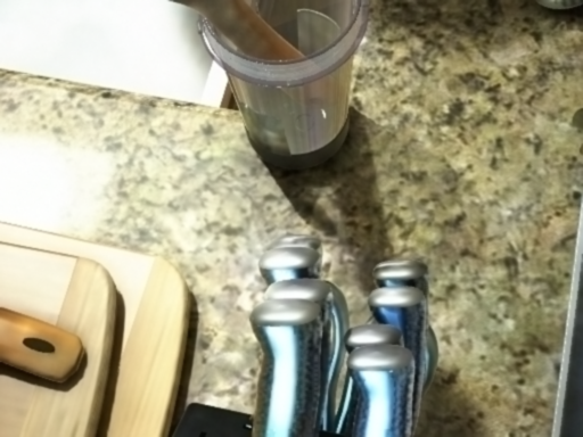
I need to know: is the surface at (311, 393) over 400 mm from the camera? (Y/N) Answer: Y.
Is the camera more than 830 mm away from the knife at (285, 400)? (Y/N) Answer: N.
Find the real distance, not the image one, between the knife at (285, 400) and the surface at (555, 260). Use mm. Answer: 385 mm.
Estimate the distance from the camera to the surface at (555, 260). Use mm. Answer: 923 mm.
